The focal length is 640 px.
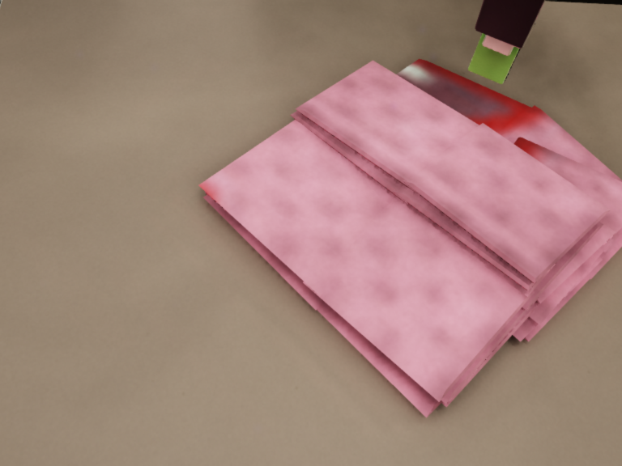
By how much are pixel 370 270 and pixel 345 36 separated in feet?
0.69

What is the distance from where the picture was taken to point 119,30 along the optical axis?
1.435ft

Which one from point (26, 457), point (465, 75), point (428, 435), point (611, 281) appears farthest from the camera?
point (465, 75)

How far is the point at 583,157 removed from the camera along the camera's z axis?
15.78 inches

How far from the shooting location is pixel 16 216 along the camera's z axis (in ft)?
1.12

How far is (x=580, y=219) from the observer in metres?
0.34

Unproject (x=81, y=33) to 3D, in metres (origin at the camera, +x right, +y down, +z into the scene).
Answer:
(-0.154, -0.134, 0.431)

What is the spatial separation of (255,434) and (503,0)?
23.5 cm

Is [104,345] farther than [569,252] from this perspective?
No

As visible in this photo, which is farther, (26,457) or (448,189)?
(448,189)

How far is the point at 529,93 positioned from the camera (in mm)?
450

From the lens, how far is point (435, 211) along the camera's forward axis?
34.0 cm

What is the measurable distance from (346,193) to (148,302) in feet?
0.39

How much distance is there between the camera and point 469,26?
1.596 ft

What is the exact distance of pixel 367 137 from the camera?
1.203 feet

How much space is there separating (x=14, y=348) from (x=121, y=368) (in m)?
0.05

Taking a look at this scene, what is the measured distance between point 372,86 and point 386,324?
159 millimetres

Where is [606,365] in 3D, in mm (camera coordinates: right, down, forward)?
(152, 68, 333)

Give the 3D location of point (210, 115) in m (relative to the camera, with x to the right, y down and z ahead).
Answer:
(-0.063, -0.074, 0.402)

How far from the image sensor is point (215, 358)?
31.0cm

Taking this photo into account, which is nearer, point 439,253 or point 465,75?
point 439,253

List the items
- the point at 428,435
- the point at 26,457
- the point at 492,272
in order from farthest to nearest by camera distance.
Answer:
the point at 492,272 > the point at 428,435 > the point at 26,457

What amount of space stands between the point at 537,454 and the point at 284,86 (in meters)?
0.27
